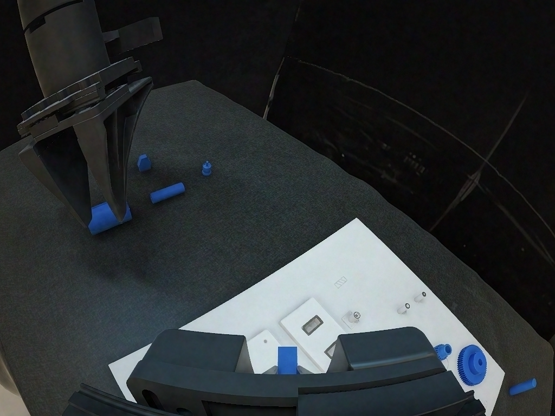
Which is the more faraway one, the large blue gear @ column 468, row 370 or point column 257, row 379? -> The large blue gear @ column 468, row 370
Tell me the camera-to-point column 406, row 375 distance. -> 0.033 metres
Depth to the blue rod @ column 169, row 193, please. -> 0.328 metres
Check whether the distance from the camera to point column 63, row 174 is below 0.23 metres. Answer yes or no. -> Yes
